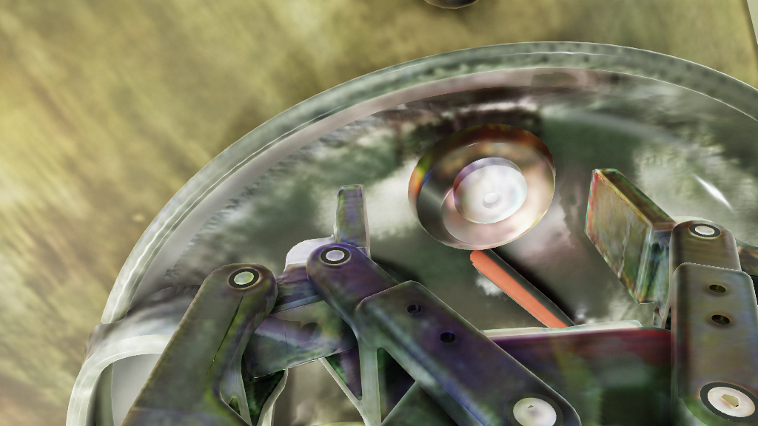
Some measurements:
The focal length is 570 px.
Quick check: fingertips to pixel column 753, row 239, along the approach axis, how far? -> ~1.8 centimeters.
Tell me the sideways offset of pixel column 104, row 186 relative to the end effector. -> Left 12.1 centimeters.
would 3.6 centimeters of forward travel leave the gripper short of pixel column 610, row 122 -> No.
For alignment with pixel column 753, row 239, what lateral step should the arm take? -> Right 10.8 centimeters.
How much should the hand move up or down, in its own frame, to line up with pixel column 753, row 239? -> Down 2.6 centimeters.
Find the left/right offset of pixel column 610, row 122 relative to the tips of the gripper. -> Right 4.6 centimeters.
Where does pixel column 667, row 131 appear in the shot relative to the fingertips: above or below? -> Above.
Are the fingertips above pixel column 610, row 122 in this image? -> No.
